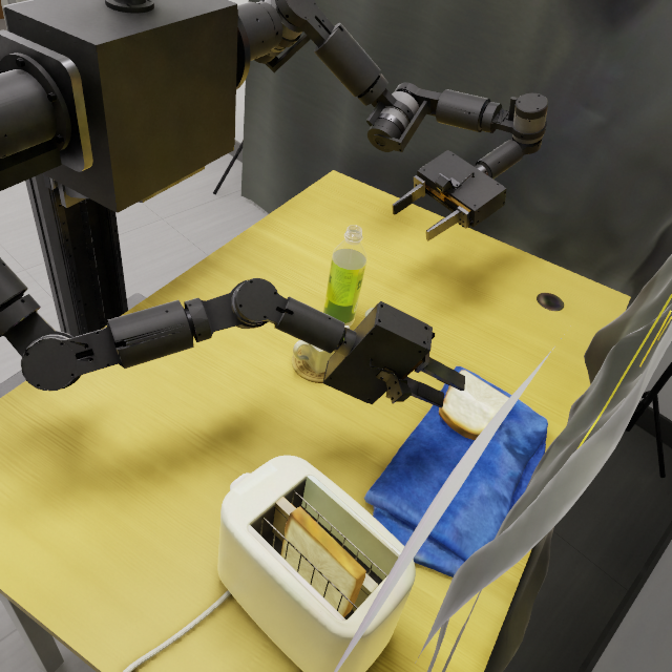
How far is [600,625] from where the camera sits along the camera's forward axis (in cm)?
161.5

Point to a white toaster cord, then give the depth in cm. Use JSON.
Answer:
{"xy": [215, 606], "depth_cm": 78.3}

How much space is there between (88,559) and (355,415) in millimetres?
457

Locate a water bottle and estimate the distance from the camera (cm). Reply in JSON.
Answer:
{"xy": [340, 295], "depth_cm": 113.5}

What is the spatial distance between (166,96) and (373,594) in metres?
0.744

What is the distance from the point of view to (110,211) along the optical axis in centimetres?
128.8

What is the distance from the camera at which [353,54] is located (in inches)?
47.16

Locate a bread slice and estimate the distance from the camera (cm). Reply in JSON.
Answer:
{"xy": [332, 559], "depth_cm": 65.3}

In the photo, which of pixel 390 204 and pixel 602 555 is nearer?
pixel 390 204

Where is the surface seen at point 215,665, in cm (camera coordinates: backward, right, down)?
(-74.0, -14.4, 39.5)

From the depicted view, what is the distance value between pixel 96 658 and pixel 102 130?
0.679 metres

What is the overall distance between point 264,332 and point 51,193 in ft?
1.536

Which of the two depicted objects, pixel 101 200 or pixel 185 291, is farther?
pixel 185 291

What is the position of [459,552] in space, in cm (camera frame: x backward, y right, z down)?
(-86.1, 17.2, 30.2)

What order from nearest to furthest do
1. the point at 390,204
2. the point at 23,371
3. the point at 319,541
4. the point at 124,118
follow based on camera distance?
the point at 319,541 → the point at 23,371 → the point at 124,118 → the point at 390,204

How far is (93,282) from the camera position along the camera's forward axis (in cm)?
136.2

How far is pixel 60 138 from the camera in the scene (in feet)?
2.726

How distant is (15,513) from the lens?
0.843 metres

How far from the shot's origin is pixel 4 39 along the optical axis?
2.620 feet

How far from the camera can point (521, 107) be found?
3.811ft
